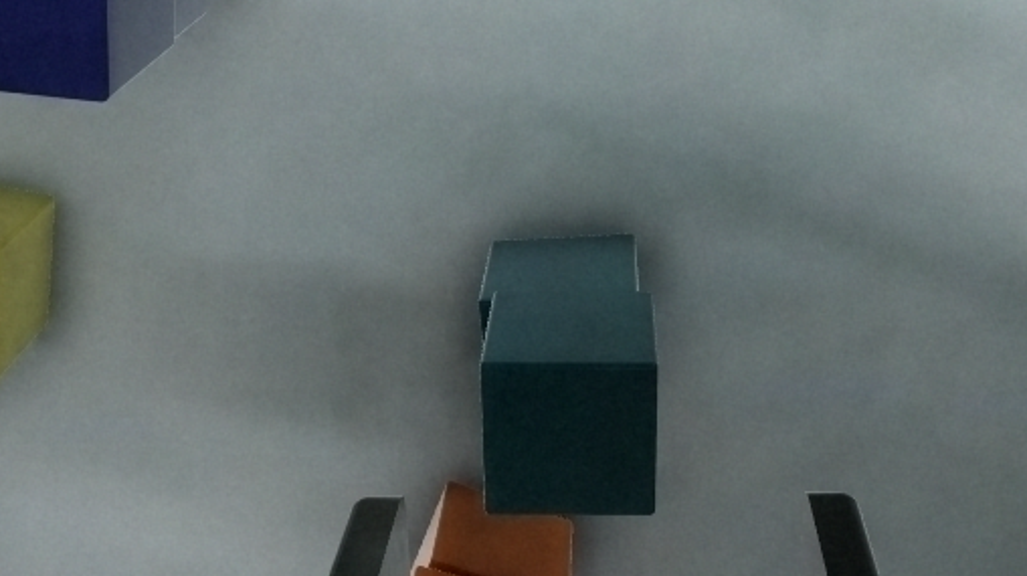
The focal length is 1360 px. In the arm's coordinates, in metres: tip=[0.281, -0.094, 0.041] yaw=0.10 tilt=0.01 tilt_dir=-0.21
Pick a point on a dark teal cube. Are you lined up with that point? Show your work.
Dark teal cube: pixel (595, 407)
Where the gripper would land: (607, 459)
Gap right in the picture ≈ -0.001 m
Gap up in the picture ≈ 0.009 m
Picture right, in the arm's axes = (cos(yaw), sin(yaw)) = (cos(0.10), sin(0.10)) = (0.995, 0.100)
Picture up, in the arm's axes = (-sin(yaw), cos(yaw)) = (-0.100, 0.995)
Move = gap right × picture right + gap up × picture up = -0.001 × (0.995, 0.100) + 0.009 × (-0.100, 0.995) = (-0.002, 0.009) m
Target = tip + move = (0.281, -0.094) + (-0.002, 0.009) = (0.279, -0.085) m
Distance to move = √((-0.002)² + 0.009²) = 0.009 m
Lined up (within 0.02 m)? 0.009 < 0.02, so yes
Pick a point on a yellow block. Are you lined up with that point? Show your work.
Yellow block: pixel (21, 231)
Where the gripper would land: (607, 459)
Gap right in the picture ≈ -0.095 m
Gap up in the picture ≈ 0.022 m
Picture right, in the arm's axes = (cos(yaw), sin(yaw)) = (cos(0.10), sin(0.10)) = (0.995, 0.100)
Picture up, in the arm's axes = (-sin(yaw), cos(yaw)) = (-0.100, 0.995)
Move = gap right × picture right + gap up × picture up = -0.095 × (0.995, 0.100) + 0.022 × (-0.100, 0.995) = (-0.097, 0.012) m
Target = tip + move = (0.281, -0.094) + (-0.097, 0.012) = (0.184, -0.082) m
Distance to move = √((-0.097)² + 0.012²) = 0.098 m
Lined up (within 0.02 m)? 0.098 ≥ 0.02, so no
